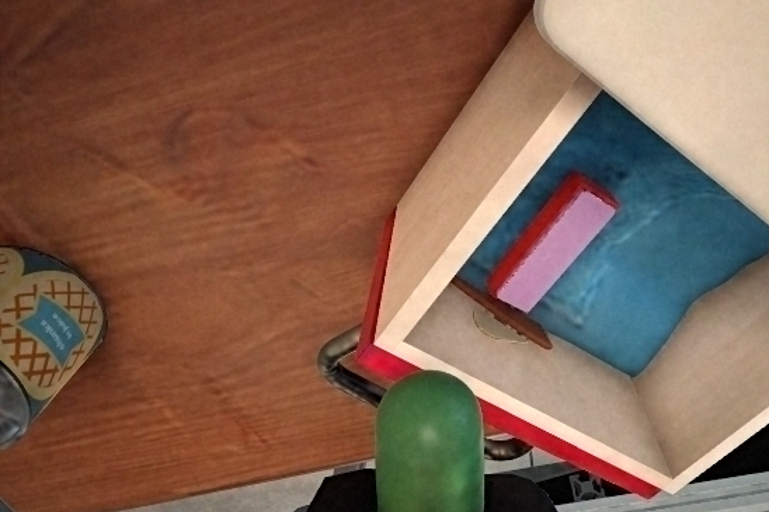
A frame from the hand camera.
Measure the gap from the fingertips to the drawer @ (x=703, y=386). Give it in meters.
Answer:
approximately 0.111 m
